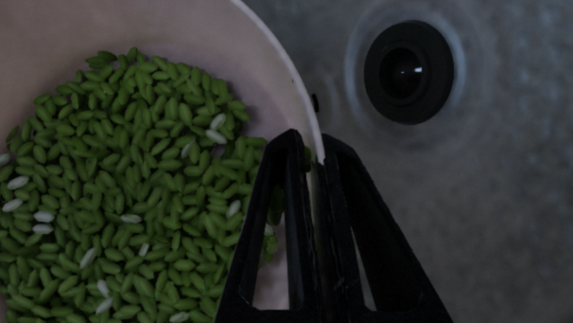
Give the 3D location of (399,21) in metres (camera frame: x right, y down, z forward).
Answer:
(0.038, -0.048, 0.187)

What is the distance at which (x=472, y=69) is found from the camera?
0.560 feet

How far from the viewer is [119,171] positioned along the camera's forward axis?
16.1cm

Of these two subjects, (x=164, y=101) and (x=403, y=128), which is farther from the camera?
(x=403, y=128)

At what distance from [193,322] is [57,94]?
0.273ft

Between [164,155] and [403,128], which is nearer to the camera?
[164,155]

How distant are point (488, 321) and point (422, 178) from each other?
50 millimetres

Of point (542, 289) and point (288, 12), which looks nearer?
point (542, 289)

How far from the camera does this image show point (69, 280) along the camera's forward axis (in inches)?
6.13

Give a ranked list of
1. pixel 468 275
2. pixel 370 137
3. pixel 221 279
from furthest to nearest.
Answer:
pixel 370 137 > pixel 468 275 > pixel 221 279

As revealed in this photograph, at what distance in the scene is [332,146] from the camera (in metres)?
0.116

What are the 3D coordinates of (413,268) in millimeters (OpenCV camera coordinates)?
(20, 16, 84)

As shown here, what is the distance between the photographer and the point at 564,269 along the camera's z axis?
0.154 m

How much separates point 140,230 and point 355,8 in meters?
0.108

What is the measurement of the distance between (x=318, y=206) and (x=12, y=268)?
0.104 metres

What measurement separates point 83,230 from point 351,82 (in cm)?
10.7

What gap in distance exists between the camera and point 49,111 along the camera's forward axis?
16.8 cm

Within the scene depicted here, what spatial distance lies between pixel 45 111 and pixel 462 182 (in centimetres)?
13.1

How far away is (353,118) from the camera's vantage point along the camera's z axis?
20.6 cm

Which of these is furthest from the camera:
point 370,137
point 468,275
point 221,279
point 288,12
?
point 288,12

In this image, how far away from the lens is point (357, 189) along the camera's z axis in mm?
109

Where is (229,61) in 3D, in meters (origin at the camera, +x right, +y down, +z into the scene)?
(-0.016, -0.029, 0.158)

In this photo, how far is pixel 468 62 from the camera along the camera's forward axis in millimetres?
171
